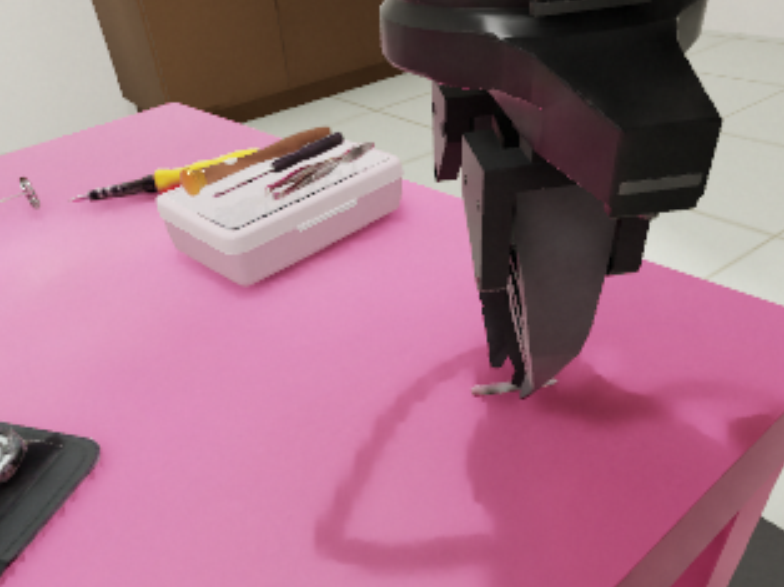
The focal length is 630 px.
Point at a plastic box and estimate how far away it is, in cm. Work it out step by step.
Location: (191, 231)
Opposite edges: (177, 247), (401, 180)
Size in pixels = sqrt((401 - 177)**2 + (247 - 180)**2) = 234 px
Real size ~ 12.3 cm
Depth = focal length * real size / size in pixels = 630 * 12.3 / 234 = 33.1 cm
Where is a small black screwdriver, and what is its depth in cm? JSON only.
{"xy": [308, 153], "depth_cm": 33.7}
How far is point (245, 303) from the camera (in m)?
0.294
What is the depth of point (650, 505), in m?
0.184
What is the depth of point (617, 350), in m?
0.239
